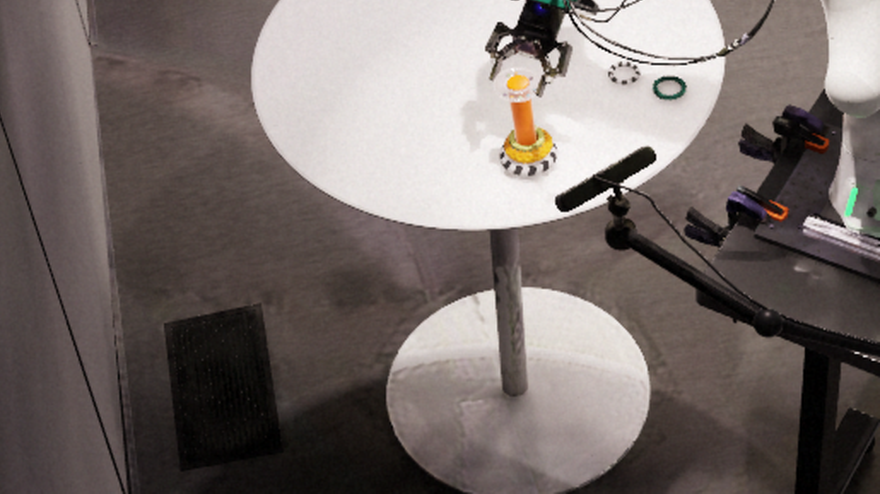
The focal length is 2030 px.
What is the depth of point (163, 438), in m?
4.709
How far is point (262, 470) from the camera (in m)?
4.610
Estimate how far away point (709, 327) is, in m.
4.752
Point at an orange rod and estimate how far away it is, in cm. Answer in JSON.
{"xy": [525, 122], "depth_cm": 364.1}
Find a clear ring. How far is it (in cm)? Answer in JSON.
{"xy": [504, 91], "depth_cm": 358.0}
